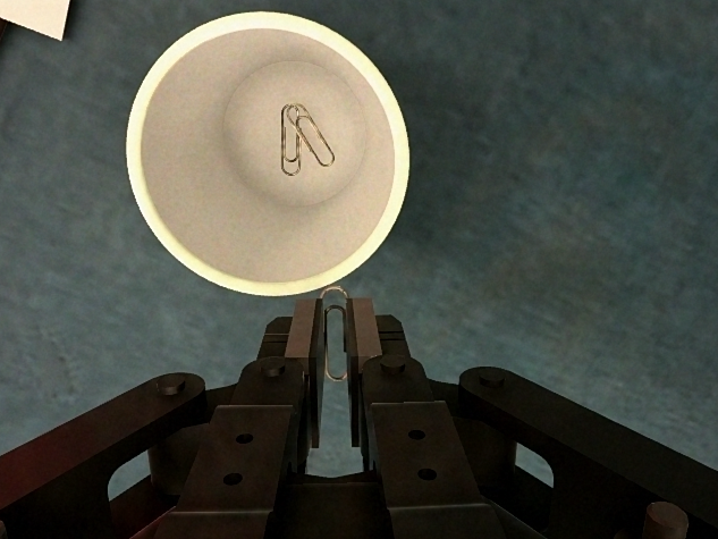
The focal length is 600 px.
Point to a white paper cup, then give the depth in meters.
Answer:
[231, 89], 0.228 meters

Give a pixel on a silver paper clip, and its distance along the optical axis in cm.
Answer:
(283, 143), 24.0 cm

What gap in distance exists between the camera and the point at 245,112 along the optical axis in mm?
237

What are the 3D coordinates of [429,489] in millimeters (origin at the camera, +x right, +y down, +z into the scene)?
(9, 28, 77)

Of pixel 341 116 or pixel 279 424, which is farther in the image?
pixel 341 116

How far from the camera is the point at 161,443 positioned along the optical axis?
108 millimetres

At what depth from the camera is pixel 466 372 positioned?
0.381 ft

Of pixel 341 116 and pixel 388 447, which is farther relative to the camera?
pixel 341 116

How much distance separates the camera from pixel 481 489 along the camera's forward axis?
11.3 cm

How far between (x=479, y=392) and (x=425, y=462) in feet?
0.100

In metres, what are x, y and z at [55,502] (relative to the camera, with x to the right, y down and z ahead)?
(-0.044, 0.034, 0.088)

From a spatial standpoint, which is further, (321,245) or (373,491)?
(321,245)

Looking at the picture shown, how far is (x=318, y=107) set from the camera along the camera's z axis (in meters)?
0.237

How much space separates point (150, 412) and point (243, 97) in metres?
0.161

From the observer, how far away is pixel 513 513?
0.352 ft

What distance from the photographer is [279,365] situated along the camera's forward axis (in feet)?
0.380

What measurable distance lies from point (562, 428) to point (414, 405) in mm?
25

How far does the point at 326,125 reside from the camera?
239 mm

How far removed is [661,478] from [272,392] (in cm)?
6.4
